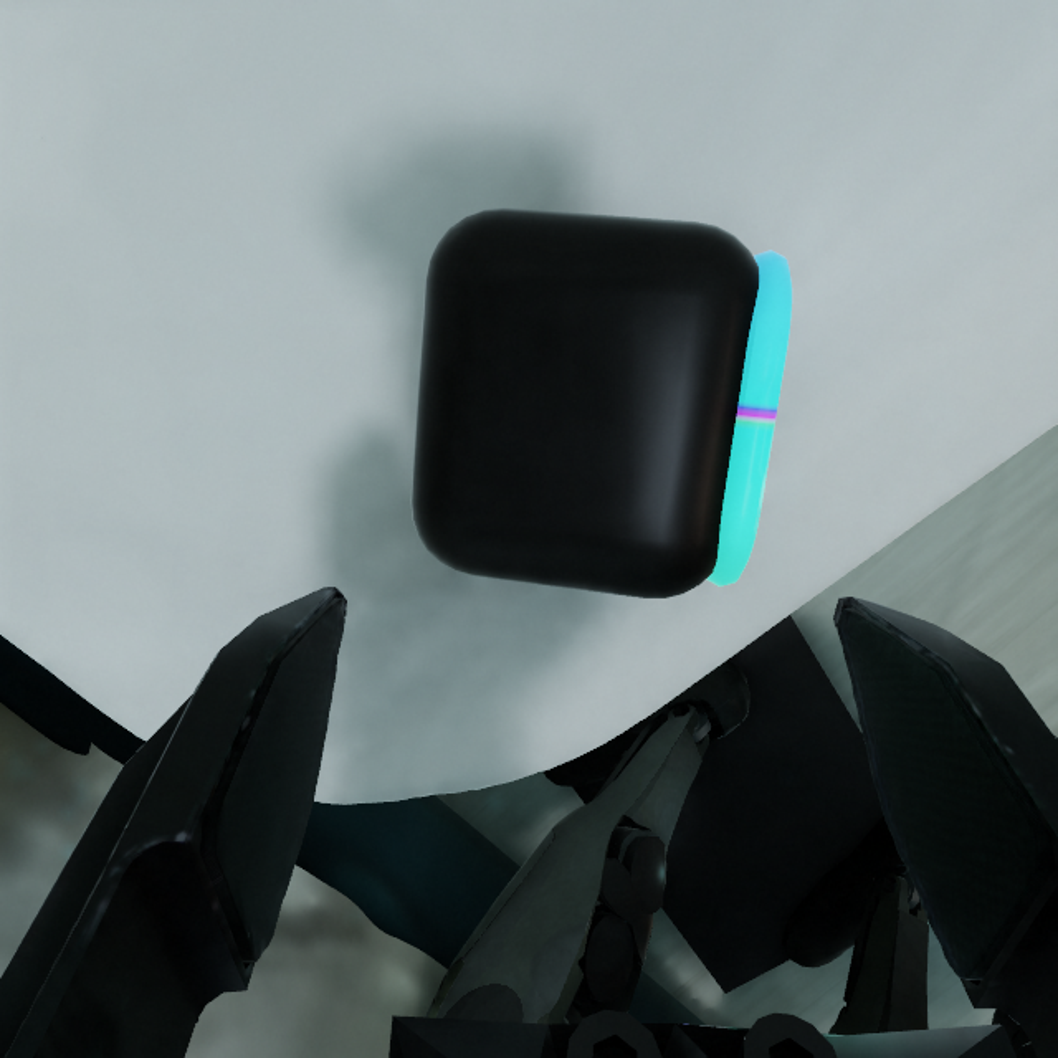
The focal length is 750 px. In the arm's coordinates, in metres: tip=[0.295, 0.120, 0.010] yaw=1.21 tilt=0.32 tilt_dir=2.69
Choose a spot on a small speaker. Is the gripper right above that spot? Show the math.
Small speaker: pixel (600, 367)
Going straight down, the gripper lands at: (574, 553)
Offset right in the picture ~ 0.003 m
Offset up in the picture ~ 0.037 m
Picture right, in the arm's axes = (cos(yaw), sin(yaw)) = (cos(1.21), sin(1.21)) = (0.353, 0.936)
Picture up, in the arm's axes = (-sin(yaw), cos(yaw)) = (-0.936, 0.353)
Move = offset right * picture right + offset up * picture up = 0.003 * (0.353, 0.936) + 0.037 * (-0.936, 0.353) = (-0.034, 0.016) m
Goal = tip + move = (0.295, 0.120) + (-0.034, 0.016) = (0.261, 0.136) m
Distance to move = sqrt((-0.034)**2 + 0.016**2) = 0.038 m
Lined up (within 0.02 m)? 0.038 >= 0.02, so no
